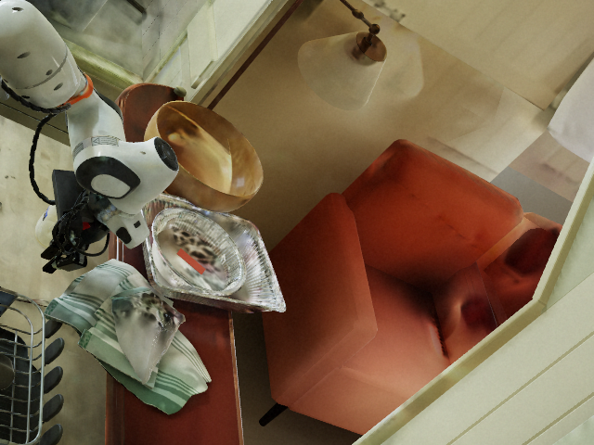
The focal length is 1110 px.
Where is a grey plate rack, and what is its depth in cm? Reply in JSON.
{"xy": [20, 396], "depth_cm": 197.0}
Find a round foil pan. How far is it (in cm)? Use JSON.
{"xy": [207, 245], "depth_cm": 234.0}
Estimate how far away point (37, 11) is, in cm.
163.7
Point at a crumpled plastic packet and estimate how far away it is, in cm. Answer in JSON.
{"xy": [140, 325], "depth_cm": 199.6}
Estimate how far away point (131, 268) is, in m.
2.135
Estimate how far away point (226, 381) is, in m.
2.125
